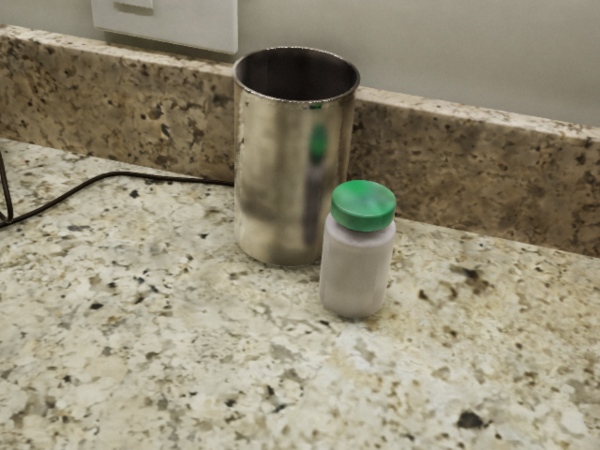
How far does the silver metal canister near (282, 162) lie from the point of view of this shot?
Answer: Approx. 51.0 cm
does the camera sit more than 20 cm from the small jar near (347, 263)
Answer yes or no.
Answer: Yes
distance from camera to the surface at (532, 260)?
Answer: Approx. 59.2 cm
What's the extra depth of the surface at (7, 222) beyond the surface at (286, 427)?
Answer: Approx. 12.7 cm
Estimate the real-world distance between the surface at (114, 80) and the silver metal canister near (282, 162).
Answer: Approx. 19.6 cm
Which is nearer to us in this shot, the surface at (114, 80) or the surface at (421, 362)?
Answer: The surface at (421, 362)
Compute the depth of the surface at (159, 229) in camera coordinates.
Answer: Approx. 59.6 cm
